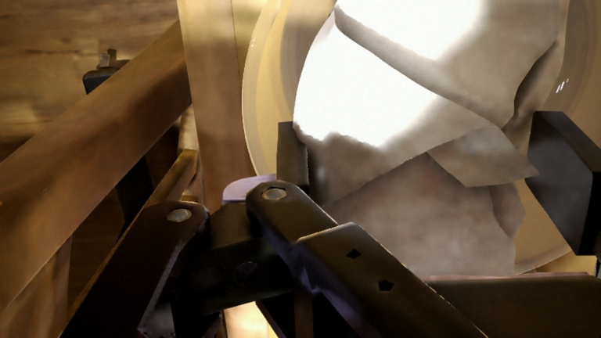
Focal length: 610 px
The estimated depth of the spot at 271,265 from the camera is 0.123 meters.
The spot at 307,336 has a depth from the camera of 0.107 meters.
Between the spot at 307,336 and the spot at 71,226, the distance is 0.191 meters.
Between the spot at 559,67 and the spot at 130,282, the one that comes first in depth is the spot at 130,282.
